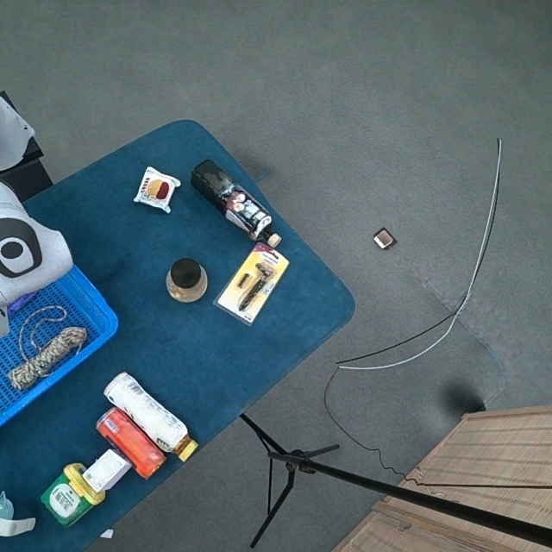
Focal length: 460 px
How far from the camera would you say the red can at [137, 444] is?
90 cm
The jar at [196, 295] from the white snack packet at [160, 184], distance?
31 cm
Now determine: the black stand at [447, 509] or the jar at [196, 295], which is farther from the camera?
the jar
Can you measure the black stand at [447, 509] to the beige rope at [27, 369]?
81 cm
Length of the straight line joining the red can at [137, 444] and the blue basket at [98, 317]?
28 cm
